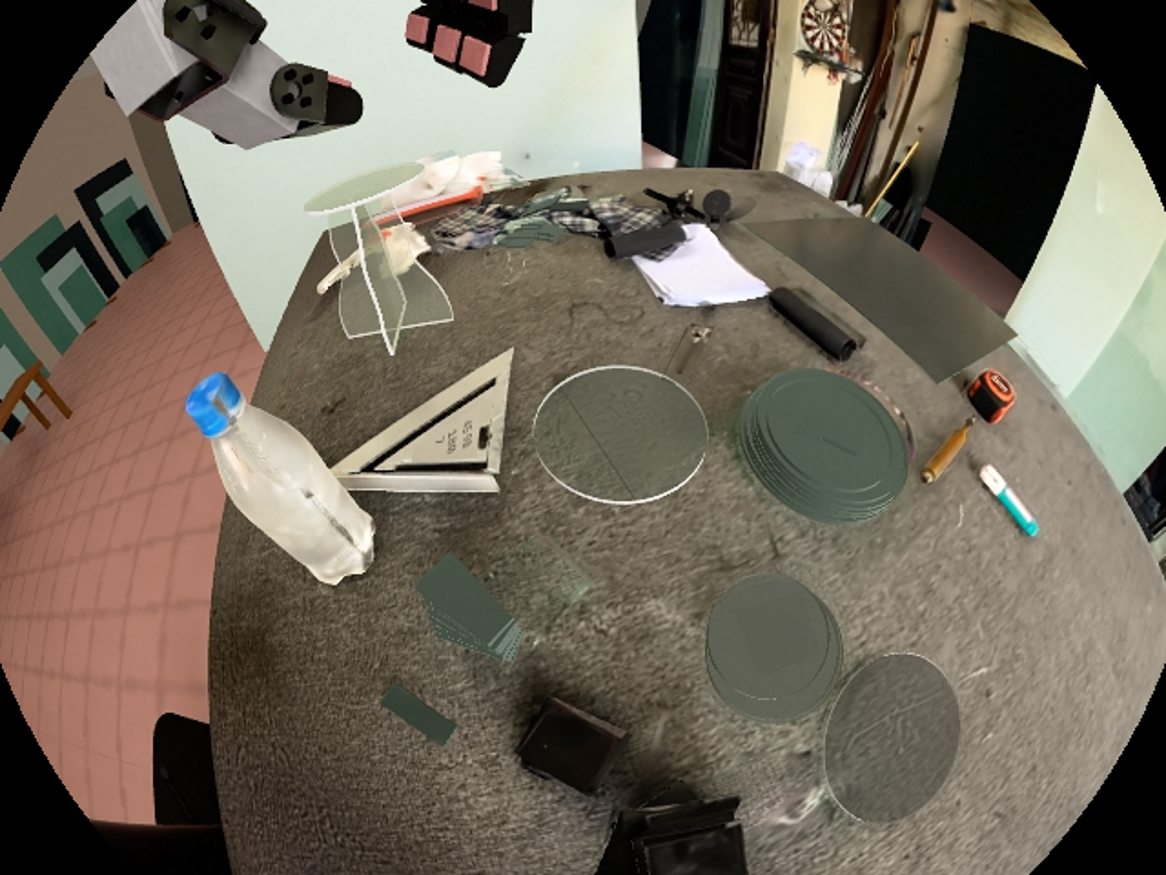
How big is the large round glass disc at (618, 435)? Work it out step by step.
True span ≈ 16.9 cm
Edges: (534, 435), (708, 435)
Span in the image = 708 − 534 = 174 px
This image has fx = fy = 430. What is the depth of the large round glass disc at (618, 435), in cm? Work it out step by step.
Depth = focal length × true span ÷ span in the image = 430 × 16.9 ÷ 174 = 41.8 cm
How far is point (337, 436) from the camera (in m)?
0.423
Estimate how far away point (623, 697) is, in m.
0.266
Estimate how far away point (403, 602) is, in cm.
31.1
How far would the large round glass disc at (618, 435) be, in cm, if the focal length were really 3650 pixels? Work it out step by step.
Depth = focal length × true span ÷ span in the image = 3650 × 16.9 ÷ 174 = 354.5 cm
